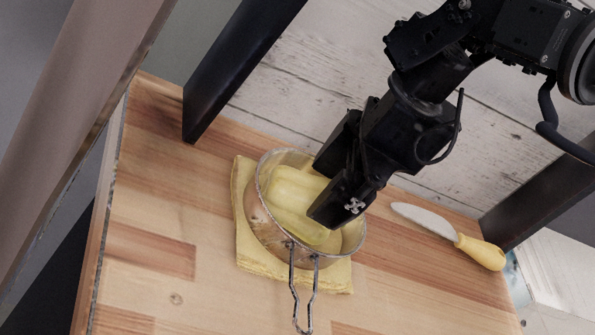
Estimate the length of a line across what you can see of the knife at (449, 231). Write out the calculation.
Actual size ≈ 11.7 cm
Opposite edges: (401, 202), (505, 264)
Size in the image = √((505 − 401)² + (264 − 202)²) = 121 px
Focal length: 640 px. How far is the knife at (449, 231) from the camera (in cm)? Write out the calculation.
Depth = focal length × actual size ÷ size in the image = 640 × 11.7 ÷ 121 = 61.9 cm
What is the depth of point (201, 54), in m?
1.183
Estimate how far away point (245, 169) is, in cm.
50.3
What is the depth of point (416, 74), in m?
0.392
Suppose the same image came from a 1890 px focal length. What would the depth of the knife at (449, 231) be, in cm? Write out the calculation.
Depth = focal length × actual size ÷ size in the image = 1890 × 11.7 ÷ 121 = 182.8 cm
